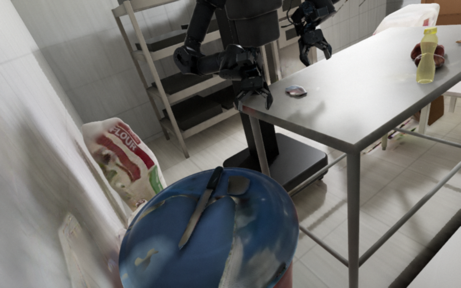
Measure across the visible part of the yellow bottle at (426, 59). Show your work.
Real size ≈ 15.4 cm
Endpoints: (424, 83), (430, 34)
Apparent size = sqrt((430 - 424)^2 + (83 - 34)^2) = 49 px
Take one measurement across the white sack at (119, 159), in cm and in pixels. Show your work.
Real size ≈ 30.4 cm
Endpoints: (102, 172), (143, 143)
Apparent size = sqrt((143 - 102)^2 + (172 - 143)^2) = 50 px
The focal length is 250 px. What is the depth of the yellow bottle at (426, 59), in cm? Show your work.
Depth = focal length * real size / apparent size = 250 * 15.4 / 49 = 78.6 cm
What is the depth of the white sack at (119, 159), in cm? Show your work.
Depth = focal length * real size / apparent size = 250 * 30.4 / 50 = 152.0 cm
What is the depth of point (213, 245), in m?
0.703
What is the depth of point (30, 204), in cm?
51.8
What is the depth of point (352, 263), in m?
1.009
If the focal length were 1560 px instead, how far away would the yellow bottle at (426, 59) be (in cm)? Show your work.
Depth = focal length * real size / apparent size = 1560 * 15.4 / 49 = 490.3 cm
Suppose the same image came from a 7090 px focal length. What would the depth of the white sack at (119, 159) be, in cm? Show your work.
Depth = focal length * real size / apparent size = 7090 * 30.4 / 50 = 4310.7 cm
